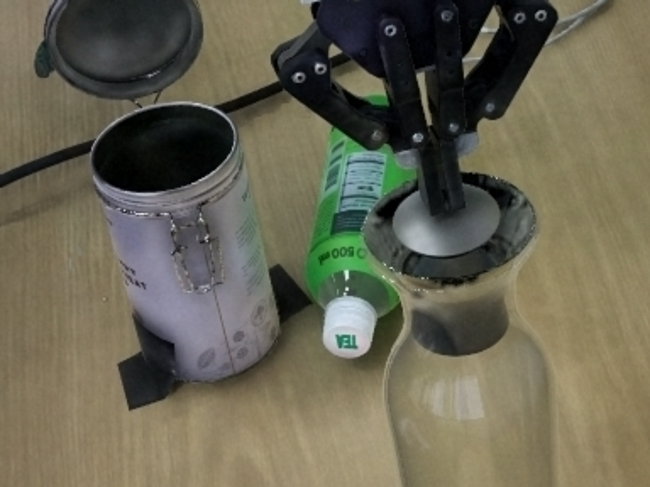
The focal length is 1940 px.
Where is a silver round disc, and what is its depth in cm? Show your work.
Position in the image: (468, 235)
Edges: (394, 230), (500, 214)
Span in pixels = √((500 − 394)² + (230 − 214)²) = 107 px
Real span ≈ 5.0 cm
Depth = focal length × real span ÷ span in pixels = 1940 × 5.0 ÷ 107 = 90.7 cm
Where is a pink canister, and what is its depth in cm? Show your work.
Position in the image: (176, 202)
Edges: (101, 202), (243, 158)
Span in pixels = √((243 − 101)² + (202 − 158)²) = 149 px
Real span ≈ 8.7 cm
Depth = focal length × real span ÷ span in pixels = 1940 × 8.7 ÷ 149 = 113.3 cm
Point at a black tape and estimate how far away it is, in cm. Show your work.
Position in the image: (143, 391)
Edges: (122, 385), (155, 374)
Span in pixels = √((155 − 122)² + (385 − 374)²) = 35 px
Real span ≈ 2.2 cm
Depth = focal length × real span ÷ span in pixels = 1940 × 2.2 ÷ 35 = 121.9 cm
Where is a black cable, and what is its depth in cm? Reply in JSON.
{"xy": [58, 158], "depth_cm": 135.4}
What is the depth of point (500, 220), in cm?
93.4
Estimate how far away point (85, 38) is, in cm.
117.1
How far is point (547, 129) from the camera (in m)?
1.37
